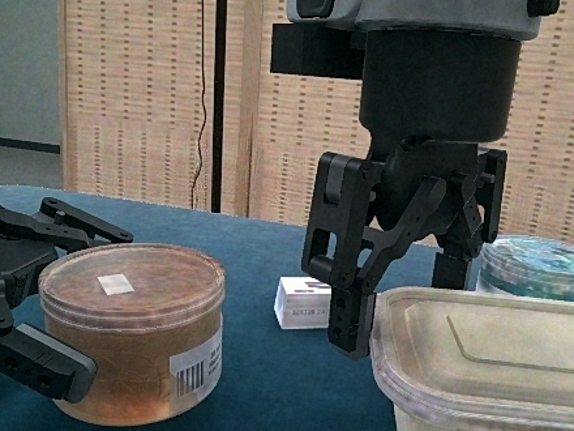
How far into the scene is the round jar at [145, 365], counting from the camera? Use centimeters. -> 24 cm from the camera.
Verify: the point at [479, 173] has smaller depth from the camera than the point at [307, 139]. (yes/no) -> yes
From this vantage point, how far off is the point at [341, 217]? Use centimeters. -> About 24 cm.
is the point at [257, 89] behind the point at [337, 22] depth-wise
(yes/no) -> yes
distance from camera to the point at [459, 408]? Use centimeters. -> Looks like 20 cm.
